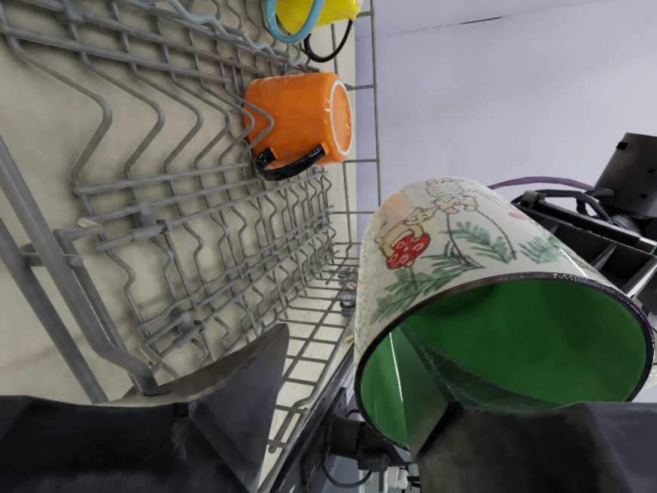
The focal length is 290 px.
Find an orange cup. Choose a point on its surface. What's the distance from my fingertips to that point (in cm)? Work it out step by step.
Where the fingertips would meet: pixel (340, 320), depth ≈ 14.1 cm
Orange cup: pixel (316, 103), depth ≈ 26.2 cm
Forward = object depth - fingertip depth = 26.2 - 14.1 = 12.1 cm
Right of the fingertips ≈ -3.1 cm
Down from the fingertips ≈ -17.4 cm
Distance = √(forward² + right² + down²) = √(12.1² + (-3.1)² + (-17.4)²) = 21.4 cm
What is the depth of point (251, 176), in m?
0.310
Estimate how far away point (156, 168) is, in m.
0.207
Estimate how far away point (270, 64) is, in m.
0.320
